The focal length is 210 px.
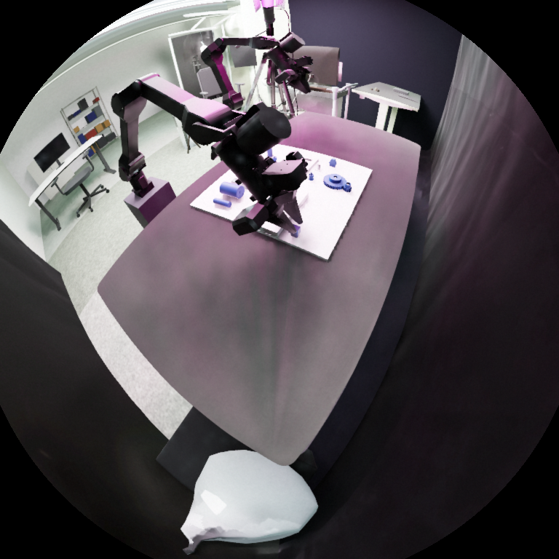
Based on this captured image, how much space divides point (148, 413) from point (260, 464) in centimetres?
87.9

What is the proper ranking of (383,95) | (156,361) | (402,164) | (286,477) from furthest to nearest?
(383,95)
(402,164)
(286,477)
(156,361)

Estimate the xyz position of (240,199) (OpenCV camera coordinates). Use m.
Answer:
(-0.097, -0.198, 0.493)

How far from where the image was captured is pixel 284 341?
332 millimetres

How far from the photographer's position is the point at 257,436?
0.260m

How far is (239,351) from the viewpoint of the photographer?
328 mm

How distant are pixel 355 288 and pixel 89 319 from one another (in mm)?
1937

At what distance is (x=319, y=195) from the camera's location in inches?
19.11

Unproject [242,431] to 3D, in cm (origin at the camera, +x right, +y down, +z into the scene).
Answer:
(-5.7, 23.6, 26.4)

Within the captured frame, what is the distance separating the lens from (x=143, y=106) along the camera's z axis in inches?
11.57

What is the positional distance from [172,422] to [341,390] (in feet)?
3.705

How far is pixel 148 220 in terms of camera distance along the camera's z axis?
0.599 m

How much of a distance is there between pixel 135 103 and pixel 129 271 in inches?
15.43

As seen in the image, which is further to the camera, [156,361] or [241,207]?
[241,207]

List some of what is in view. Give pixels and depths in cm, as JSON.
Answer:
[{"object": "cart", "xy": [341, 94], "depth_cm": 126.2}, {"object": "desk", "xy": [383, 94], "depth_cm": 117.4}, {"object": "white sack", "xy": [248, 487], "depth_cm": 41.9}]

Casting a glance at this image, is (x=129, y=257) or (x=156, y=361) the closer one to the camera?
(x=156, y=361)

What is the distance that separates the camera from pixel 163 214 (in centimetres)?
50.5

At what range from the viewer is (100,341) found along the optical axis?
1.135 metres
